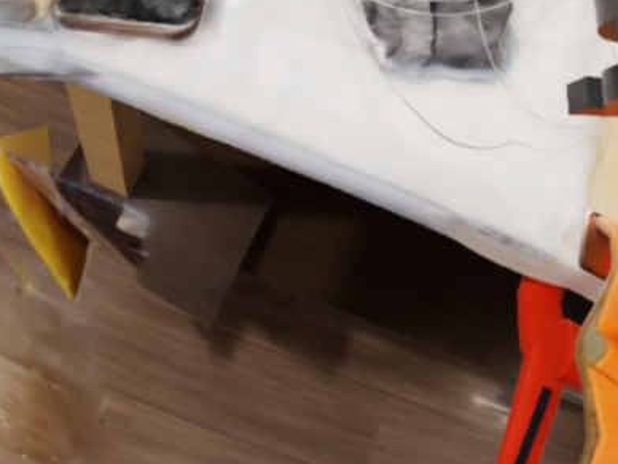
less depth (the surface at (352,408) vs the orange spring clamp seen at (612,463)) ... the orange spring clamp seen at (612,463)
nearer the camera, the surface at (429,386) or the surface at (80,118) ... the surface at (80,118)
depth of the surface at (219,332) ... 124.0cm
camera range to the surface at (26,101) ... 133.5cm
